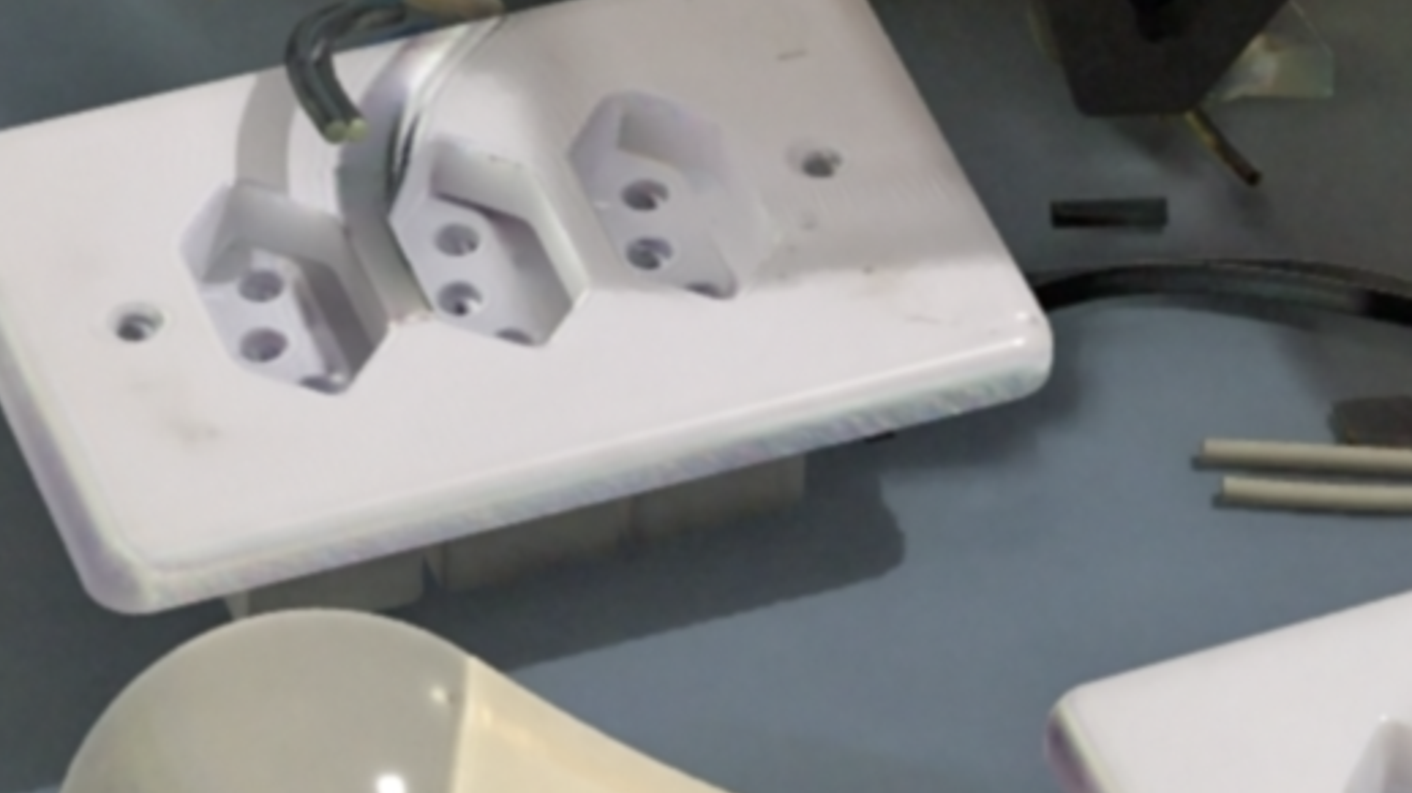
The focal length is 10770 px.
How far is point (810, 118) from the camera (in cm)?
126.9
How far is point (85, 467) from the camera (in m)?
1.218
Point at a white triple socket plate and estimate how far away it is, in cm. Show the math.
Pixel: (595, 295)
Opposite edges: (5, 413), (972, 190)
Size in pixels = sqrt((972 - 5)^2 + (413 - 190)^2) = 992 px
Physical size: about 11.7 cm
Distance = focal length * physical size / size in pixels = 10770 * 11.7 / 992 = 127.0 cm
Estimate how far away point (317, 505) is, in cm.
121.6
